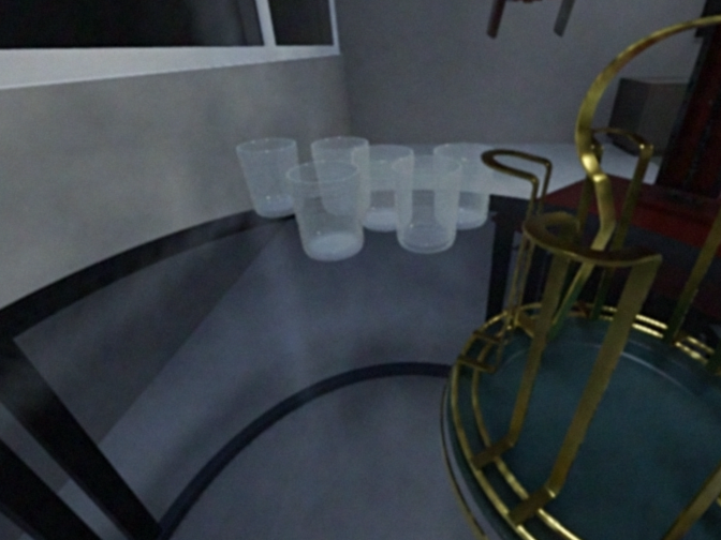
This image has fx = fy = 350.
How far is the clear drinking glass located at (x=437, y=219) from me, looking through this camera? -> 38.9 centimeters
Hey, how wide's the clear drinking glass located at (x=437, y=219)? -> 7.1 centimeters
How far would I have to move to get from the gold cup rack located at (x=666, y=491) to the clear drinking glass located at (x=437, y=219) in a straight line? -> 28.0 centimeters
Give me a length estimate for the clear drinking glass located at (x=437, y=219). -> 12.0 centimeters
